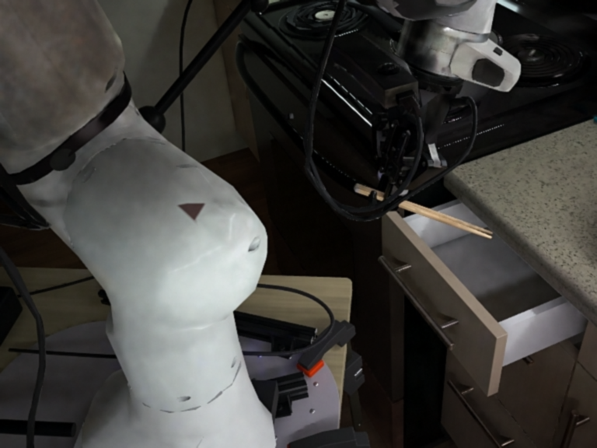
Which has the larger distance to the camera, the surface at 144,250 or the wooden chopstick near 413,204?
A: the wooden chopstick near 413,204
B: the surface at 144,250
A
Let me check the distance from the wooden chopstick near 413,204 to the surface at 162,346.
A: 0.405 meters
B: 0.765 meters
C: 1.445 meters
A
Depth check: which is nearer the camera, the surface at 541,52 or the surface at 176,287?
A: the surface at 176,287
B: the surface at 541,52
A
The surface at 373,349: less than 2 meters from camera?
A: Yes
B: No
A
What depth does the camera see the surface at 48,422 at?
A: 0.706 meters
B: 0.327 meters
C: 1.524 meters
A
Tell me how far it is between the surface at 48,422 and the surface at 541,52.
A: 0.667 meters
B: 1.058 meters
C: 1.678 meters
B
